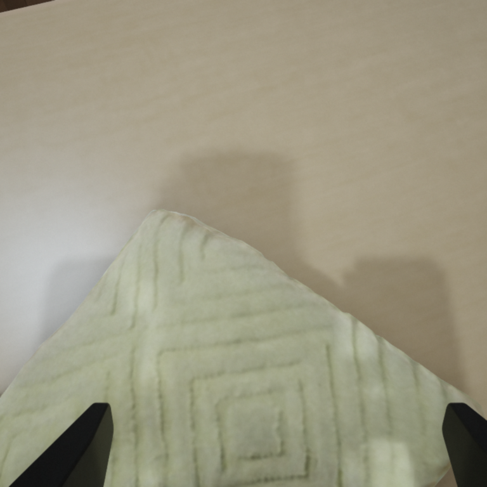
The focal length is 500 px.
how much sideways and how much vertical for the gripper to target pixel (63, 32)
Go 131 millimeters to the left and 79 millimeters up.

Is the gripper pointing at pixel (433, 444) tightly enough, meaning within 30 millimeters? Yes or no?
no

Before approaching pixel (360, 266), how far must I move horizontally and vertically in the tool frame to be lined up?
To center pixel (360, 266) on the tool axis, the gripper moves 53 millimeters to the right and 28 millimeters down.

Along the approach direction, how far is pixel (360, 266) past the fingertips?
Roughly 134 millimeters.

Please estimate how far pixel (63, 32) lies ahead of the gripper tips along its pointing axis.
269 millimeters in the pointing direction.

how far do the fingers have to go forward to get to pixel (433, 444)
25 millimeters or so.

